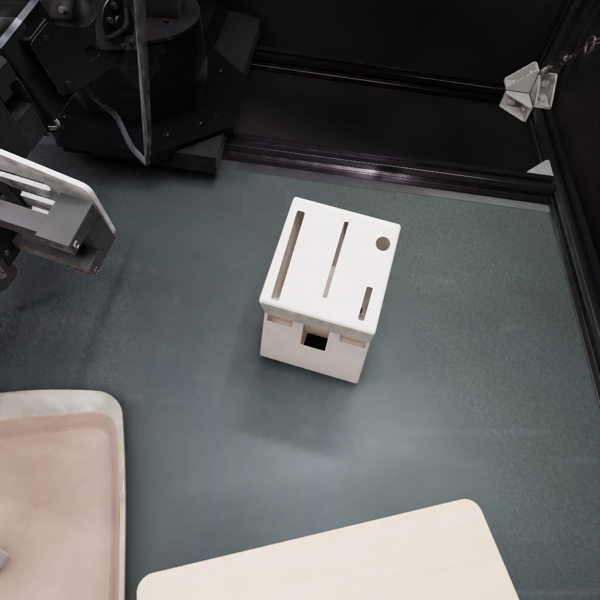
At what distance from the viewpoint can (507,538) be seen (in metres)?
0.34

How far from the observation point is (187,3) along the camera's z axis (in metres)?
0.49

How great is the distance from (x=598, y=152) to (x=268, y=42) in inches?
15.54

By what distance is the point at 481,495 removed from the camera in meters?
0.36

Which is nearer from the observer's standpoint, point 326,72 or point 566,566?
point 566,566

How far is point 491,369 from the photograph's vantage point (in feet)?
1.38

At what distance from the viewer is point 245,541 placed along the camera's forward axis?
0.33 metres

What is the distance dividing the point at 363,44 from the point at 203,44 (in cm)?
21.5

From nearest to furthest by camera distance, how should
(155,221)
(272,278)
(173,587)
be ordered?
(173,587) → (272,278) → (155,221)

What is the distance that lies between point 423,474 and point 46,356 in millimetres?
276

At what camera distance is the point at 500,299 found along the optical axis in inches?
18.25

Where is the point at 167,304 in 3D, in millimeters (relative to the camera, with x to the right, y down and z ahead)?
(-104, 4, 427)

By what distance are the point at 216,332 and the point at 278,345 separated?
0.06 metres

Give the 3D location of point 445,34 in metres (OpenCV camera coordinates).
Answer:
(0.163, -0.298, 0.613)

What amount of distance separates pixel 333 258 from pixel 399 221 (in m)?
0.21

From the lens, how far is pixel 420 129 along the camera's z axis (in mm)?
601

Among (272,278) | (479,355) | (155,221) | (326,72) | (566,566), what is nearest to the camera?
(272,278)

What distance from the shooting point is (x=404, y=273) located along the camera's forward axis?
0.47 m

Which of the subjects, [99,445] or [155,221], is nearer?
[99,445]

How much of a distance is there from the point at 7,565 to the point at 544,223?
509 mm

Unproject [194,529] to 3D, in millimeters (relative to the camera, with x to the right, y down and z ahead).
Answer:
(-64, 139, 330)

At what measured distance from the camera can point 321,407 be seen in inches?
15.24

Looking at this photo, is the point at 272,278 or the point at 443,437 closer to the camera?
the point at 272,278
